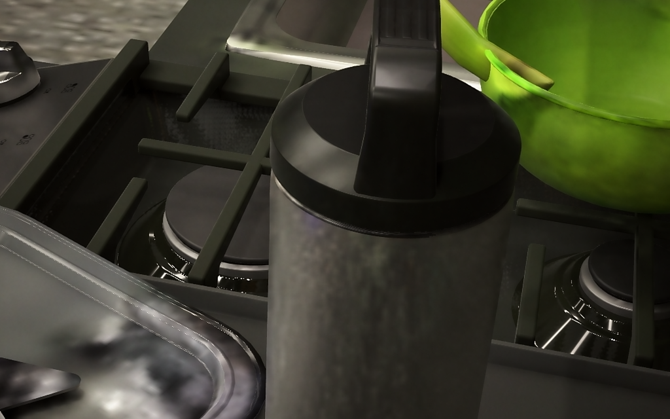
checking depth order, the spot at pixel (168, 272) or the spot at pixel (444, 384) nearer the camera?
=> The spot at pixel (444, 384).
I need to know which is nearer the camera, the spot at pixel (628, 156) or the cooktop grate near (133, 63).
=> The spot at pixel (628, 156).
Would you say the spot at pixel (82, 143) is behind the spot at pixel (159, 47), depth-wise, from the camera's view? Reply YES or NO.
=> NO.
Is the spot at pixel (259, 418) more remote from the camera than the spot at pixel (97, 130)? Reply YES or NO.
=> NO.
